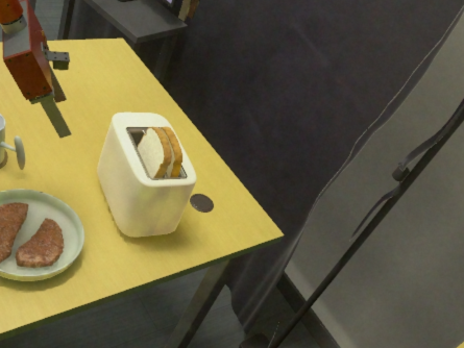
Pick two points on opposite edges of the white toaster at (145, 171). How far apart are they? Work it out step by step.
Actual span ~ 26.6 cm
Opposite edges: (122, 112), (169, 233)
Span in the image = sqrt((169 - 122)**2 + (233 - 112)**2) = 130 px
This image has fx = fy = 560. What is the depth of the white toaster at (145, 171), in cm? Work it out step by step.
Depth = focal length * actual span / span in the image = 560 * 26.6 / 130 = 114.6 cm
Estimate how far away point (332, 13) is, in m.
1.519
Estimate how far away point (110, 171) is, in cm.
115.8
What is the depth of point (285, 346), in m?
2.074
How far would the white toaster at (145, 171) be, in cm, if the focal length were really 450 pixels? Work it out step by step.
Depth = focal length * actual span / span in the image = 450 * 26.6 / 130 = 92.1 cm
